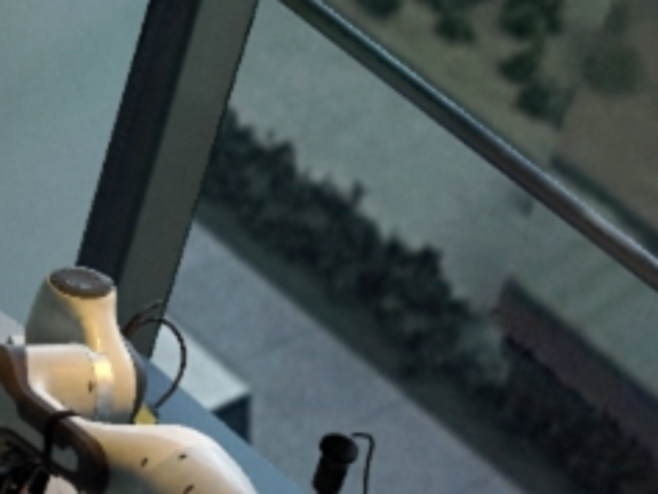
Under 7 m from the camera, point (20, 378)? yes
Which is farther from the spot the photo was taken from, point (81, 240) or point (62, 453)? point (81, 240)
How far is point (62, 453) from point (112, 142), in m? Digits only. 2.10
